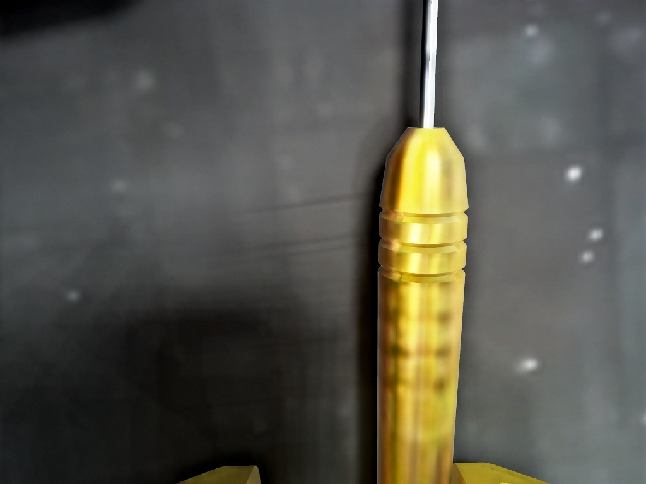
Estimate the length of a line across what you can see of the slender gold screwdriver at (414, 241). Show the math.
Real span ≈ 1.1 cm
Endpoints: (379, 240), (466, 244)
Span in pixels = √((466 − 379)² + (244 − 240)²) = 87 px
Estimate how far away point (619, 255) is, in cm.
8.6
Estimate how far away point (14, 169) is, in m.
0.085
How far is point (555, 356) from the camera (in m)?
0.089
